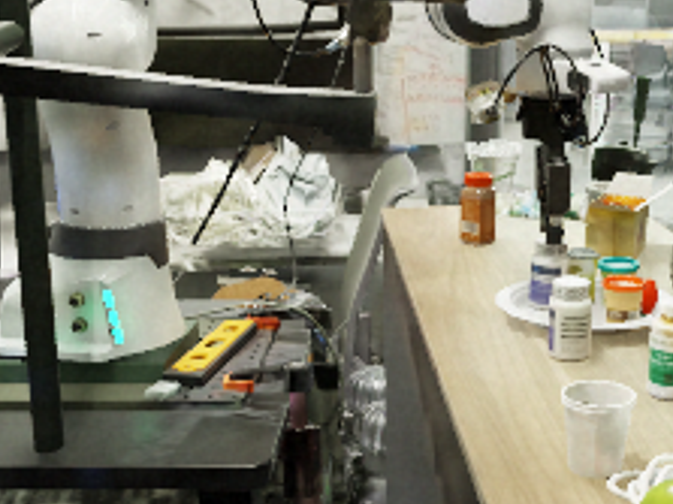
Q: Could you check which is nearer to the camera, the spot at [396, 161] or the spice bottle at [478, 218]?
A: The spice bottle at [478, 218]
Q: Depth of the open carton at [614, 239] from the viewer (cm)? A rough figure will do.
A: 150cm
Q: Looking at this photo, what's the depth of the spirit level at [188, 369] (cm)? A rough figure will do.
A: 123cm
